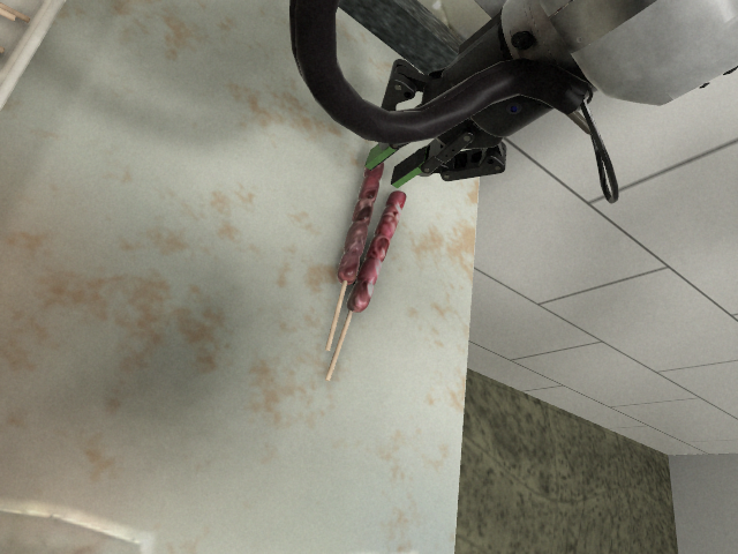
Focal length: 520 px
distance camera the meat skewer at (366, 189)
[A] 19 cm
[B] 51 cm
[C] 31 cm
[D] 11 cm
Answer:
B
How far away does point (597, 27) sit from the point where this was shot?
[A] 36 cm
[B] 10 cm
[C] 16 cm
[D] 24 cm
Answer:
D
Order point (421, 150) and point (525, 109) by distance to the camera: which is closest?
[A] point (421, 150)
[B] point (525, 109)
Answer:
B
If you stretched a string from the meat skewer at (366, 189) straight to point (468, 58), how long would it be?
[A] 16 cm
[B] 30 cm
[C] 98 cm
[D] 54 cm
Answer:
A
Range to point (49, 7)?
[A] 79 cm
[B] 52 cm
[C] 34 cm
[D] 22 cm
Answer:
C
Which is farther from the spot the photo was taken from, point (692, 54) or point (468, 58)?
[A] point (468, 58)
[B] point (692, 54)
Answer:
A
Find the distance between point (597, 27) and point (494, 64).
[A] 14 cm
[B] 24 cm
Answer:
A
